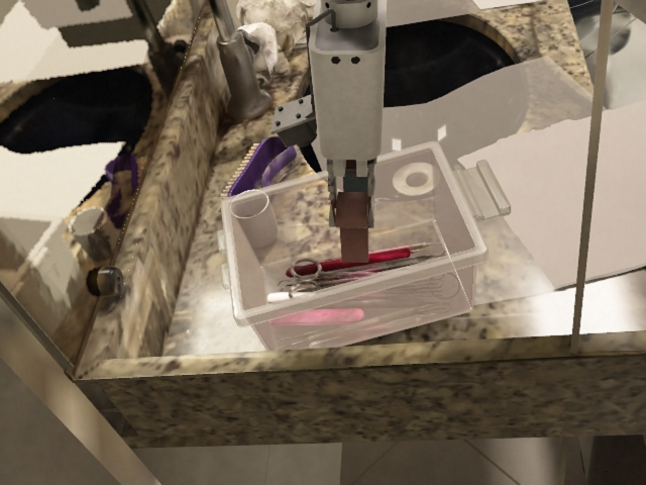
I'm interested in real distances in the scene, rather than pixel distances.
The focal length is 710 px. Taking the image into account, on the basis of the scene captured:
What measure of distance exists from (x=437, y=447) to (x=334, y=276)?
2.968 feet

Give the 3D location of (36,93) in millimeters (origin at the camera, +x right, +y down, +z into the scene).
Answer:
(-194, -101, 484)

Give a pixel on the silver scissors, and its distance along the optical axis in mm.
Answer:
(360, 276), 614 mm

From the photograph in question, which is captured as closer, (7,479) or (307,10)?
(7,479)

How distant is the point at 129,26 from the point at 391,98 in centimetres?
42.0

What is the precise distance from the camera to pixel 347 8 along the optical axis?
40.8cm

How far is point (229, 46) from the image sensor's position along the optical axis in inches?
30.15

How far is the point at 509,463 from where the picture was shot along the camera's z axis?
4.463 ft

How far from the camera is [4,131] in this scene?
0.446m

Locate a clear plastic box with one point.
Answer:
(277, 213)

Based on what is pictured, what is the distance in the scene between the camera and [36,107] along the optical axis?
483 millimetres

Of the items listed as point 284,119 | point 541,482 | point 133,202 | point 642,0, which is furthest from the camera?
point 541,482

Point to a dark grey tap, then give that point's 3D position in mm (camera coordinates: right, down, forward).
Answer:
[241,88], at (-91, -173, 803)

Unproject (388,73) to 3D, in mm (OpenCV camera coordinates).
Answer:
(88, -228, 962)

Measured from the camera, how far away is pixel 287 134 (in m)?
0.486

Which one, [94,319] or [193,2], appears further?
[193,2]

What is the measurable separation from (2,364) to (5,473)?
6.5 centimetres

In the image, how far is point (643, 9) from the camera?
41.6 centimetres

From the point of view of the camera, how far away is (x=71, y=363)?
0.495 m

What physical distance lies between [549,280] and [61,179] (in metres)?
0.385
